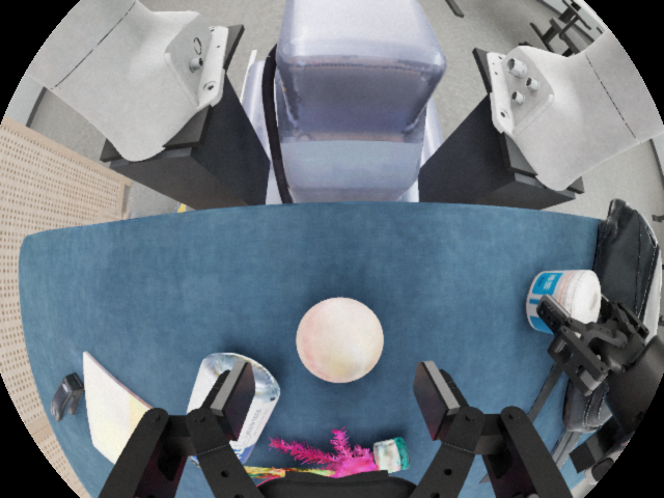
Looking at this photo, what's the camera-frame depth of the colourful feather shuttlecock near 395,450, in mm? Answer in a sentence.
The distance between the lens and the colourful feather shuttlecock near 395,450 is 164 mm.
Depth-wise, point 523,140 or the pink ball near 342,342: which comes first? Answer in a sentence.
Of the pink ball near 342,342 and point 523,140, the one nearer the lens is the pink ball near 342,342.
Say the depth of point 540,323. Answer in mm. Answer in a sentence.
Point 540,323 sits 182 mm from the camera.
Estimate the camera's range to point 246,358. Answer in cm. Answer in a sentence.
Point 246,358 sits 18.5 cm from the camera.
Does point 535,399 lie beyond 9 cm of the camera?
yes
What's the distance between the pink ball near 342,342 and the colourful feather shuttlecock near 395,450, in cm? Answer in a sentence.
The real-world distance between the pink ball near 342,342 and the colourful feather shuttlecock near 395,450 is approximately 13.9 cm.
